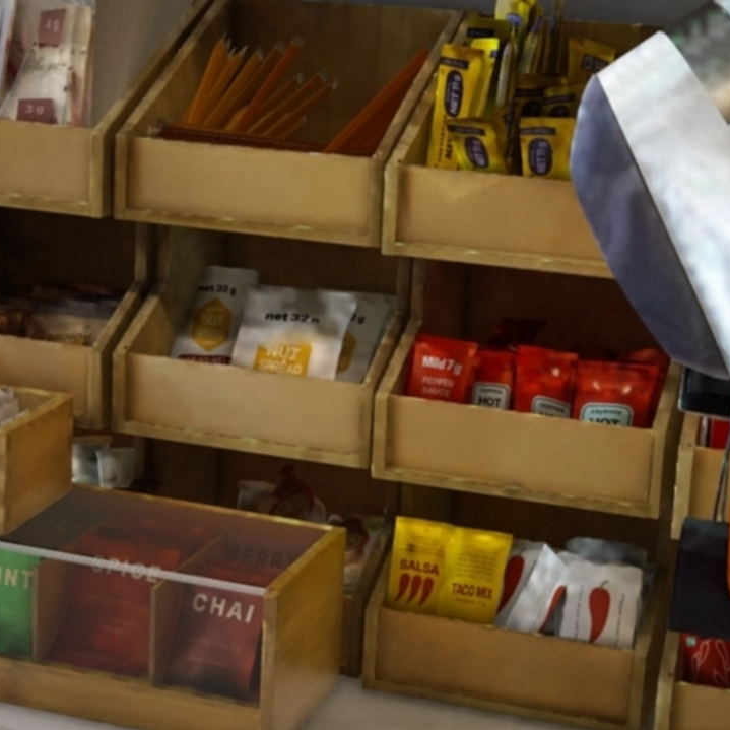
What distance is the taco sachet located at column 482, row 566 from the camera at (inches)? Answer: 42.3 in
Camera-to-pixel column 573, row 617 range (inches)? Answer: 41.2 in
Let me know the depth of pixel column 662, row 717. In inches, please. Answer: 39.6 in
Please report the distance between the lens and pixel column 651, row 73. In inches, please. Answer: 23.3 in
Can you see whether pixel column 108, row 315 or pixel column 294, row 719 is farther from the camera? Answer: pixel column 108, row 315
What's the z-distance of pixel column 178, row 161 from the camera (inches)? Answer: 42.2 in
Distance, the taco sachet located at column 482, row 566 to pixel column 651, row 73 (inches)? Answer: 20.8 in
